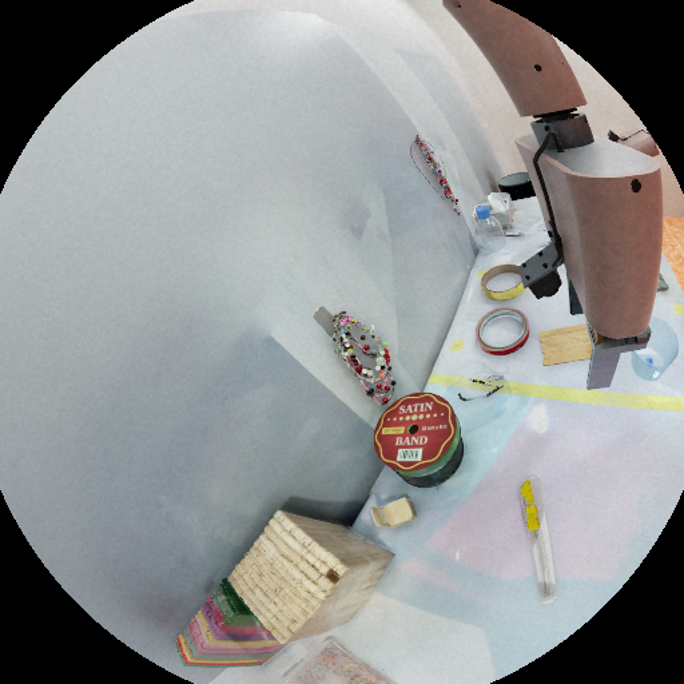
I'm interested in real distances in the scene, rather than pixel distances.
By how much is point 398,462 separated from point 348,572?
11.3cm

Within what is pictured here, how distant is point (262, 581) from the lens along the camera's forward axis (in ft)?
0.483

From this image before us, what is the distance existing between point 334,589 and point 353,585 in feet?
0.099

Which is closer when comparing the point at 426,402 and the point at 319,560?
the point at 319,560

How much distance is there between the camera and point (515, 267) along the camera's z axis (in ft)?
1.217

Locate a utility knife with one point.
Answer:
(531,493)

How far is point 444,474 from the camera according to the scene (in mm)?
233

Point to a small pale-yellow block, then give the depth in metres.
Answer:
(396,515), 0.229 metres

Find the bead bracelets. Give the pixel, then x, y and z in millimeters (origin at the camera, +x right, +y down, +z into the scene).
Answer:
(380, 360), at (38, 18, 255)

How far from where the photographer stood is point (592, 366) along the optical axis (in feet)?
0.385

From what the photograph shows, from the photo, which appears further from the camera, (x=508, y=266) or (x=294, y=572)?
(x=508, y=266)

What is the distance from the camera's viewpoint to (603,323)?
78 millimetres

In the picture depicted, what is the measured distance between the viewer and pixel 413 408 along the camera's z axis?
25.7 cm

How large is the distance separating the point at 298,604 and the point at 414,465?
0.163 metres

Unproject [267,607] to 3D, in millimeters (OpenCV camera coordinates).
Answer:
(-63, 224, 126)

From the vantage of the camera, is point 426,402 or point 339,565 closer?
point 339,565

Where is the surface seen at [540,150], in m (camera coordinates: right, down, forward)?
(0.097, -0.094, 0.073)

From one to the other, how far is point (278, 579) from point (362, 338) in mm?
240

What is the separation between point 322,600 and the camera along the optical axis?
0.405 ft

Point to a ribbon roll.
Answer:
(405, 428)

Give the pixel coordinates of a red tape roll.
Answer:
(517,344)

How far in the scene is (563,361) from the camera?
0.760 ft
